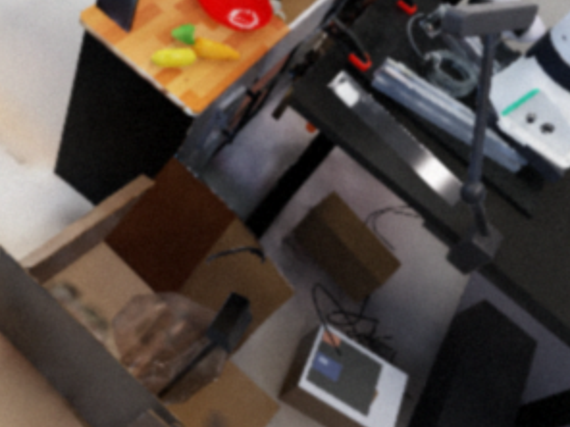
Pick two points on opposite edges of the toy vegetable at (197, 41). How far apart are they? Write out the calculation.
Actual size ~ 12.4 cm
Endpoints: (173, 28), (230, 61)
Apparent size = sqrt((230 - 173)**2 + (61 - 28)**2) = 66 px
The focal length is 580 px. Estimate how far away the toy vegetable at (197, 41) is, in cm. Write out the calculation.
Depth = focal length * actual size / apparent size = 580 * 12.4 / 66 = 109.0 cm
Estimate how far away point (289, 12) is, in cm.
148.8
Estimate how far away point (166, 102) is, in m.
1.171
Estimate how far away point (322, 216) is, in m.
1.681
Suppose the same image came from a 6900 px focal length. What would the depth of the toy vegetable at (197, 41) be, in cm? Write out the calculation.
Depth = focal length * actual size / apparent size = 6900 * 12.4 / 66 = 1296.4 cm
